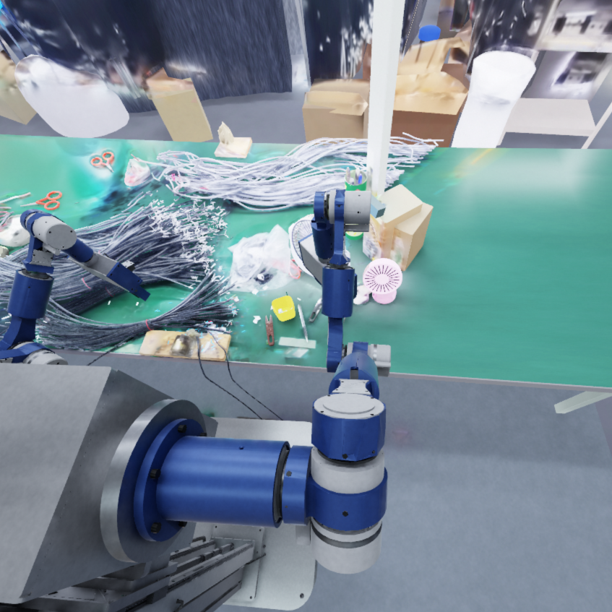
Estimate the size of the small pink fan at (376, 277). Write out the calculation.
Real span ≈ 10.9 cm
Edge pixels: (364, 272), (398, 287)
Span in the image = √((398 - 364)² + (287 - 272)²) = 37 px
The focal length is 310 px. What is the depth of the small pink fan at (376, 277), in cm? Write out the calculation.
Distance = focal length × real span / span in the image = 310 × 10.9 / 37 = 91.3 cm
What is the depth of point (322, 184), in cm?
114.6
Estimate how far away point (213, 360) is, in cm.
88.9
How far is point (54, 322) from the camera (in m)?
0.927
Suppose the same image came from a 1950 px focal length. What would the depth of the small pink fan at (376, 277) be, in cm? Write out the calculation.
Distance = focal length × real span / span in the image = 1950 × 10.9 / 37 = 574.5 cm
